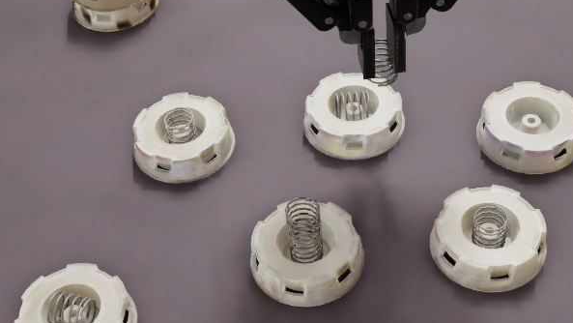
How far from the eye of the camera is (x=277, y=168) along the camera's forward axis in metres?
0.60

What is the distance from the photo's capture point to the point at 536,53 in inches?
25.77

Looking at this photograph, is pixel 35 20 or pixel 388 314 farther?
pixel 35 20

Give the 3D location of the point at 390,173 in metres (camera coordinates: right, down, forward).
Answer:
(0.065, 0.007, 0.592)

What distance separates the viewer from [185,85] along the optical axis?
660 millimetres

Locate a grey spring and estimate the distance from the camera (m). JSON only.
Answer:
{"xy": [320, 243], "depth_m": 0.536}

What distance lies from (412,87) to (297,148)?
93 mm

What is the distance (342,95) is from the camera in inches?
23.87

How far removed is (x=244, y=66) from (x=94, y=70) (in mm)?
107

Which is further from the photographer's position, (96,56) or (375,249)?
(96,56)

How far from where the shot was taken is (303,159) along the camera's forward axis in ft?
1.99

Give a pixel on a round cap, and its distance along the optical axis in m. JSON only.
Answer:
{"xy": [123, 22], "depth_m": 0.702}

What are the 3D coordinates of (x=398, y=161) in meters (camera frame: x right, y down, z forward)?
(0.070, 0.000, 0.598)

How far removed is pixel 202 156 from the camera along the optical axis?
593mm

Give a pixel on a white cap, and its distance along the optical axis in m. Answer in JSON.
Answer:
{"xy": [477, 267], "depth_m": 0.517}

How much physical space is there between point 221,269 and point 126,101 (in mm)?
162

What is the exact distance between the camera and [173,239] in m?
0.57

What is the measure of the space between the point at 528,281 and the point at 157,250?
0.698 feet

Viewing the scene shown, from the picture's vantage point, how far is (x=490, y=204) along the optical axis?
547 millimetres

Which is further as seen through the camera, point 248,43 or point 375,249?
point 248,43
